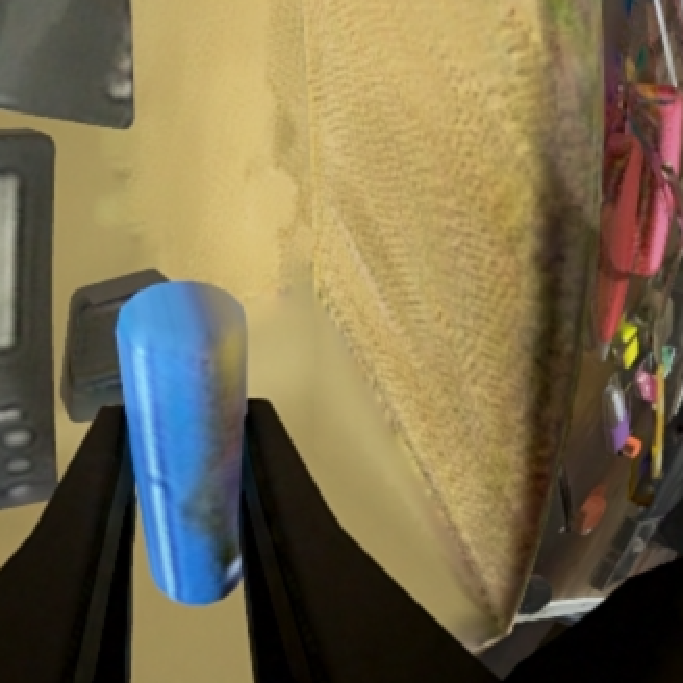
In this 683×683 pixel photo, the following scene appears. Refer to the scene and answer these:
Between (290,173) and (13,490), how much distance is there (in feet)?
0.397

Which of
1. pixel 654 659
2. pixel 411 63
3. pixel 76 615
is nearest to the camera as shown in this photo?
pixel 654 659

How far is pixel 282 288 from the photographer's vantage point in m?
0.194

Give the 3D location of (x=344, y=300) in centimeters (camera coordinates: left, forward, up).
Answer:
(-0.1, 18.6, 1.2)

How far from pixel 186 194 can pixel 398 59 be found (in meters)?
0.071

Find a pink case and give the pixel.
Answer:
(648, 103)

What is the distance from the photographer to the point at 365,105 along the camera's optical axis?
0.499ft

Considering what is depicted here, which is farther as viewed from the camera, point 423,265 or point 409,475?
point 409,475

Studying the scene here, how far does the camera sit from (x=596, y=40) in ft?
0.302

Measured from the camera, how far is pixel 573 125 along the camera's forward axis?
0.101 metres

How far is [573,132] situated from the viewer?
0.334ft

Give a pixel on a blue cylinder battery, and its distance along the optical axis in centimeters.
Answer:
(173,398), 8.3 centimeters

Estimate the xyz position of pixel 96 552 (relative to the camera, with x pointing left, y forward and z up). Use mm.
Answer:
(26, 63, -25)

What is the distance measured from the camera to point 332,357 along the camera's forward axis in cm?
20.1

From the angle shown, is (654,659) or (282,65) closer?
(654,659)

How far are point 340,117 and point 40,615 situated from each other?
0.147 m

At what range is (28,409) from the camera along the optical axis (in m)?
0.127

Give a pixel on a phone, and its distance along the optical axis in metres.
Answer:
(69, 15), 0.100 metres

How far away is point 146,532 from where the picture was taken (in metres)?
0.105

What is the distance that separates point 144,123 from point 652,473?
1.558 feet
